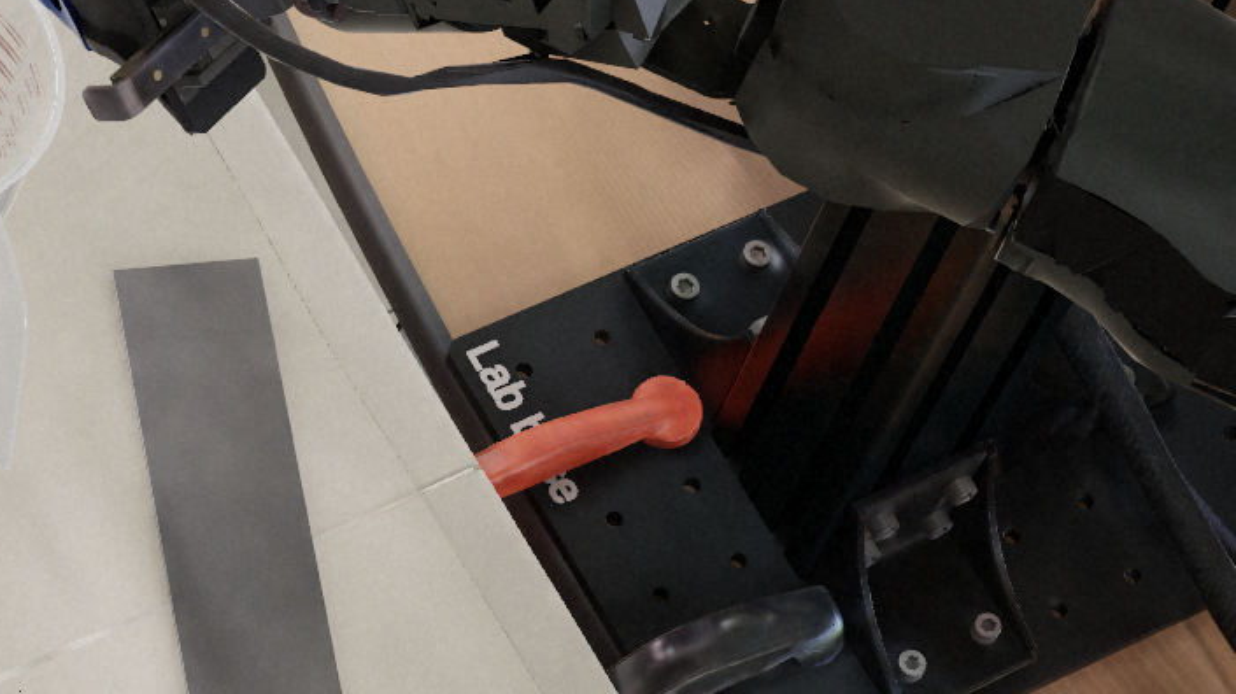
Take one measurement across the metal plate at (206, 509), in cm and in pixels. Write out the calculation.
Actual size ≈ 4.4 cm
Opposite edges: (150, 495), (299, 469)
Size in pixels = √((299 − 150)² + (495 − 469)²) = 151 px
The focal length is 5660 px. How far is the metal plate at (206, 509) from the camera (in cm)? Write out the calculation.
Depth = focal length × actual size / size in pixels = 5660 × 4.4 / 151 = 164.9 cm
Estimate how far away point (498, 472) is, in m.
1.842
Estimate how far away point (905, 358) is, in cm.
173.5
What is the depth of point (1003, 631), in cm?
186.1
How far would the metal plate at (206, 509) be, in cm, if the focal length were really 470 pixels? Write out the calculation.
Depth = focal length × actual size / size in pixels = 470 × 4.4 / 151 = 13.7 cm
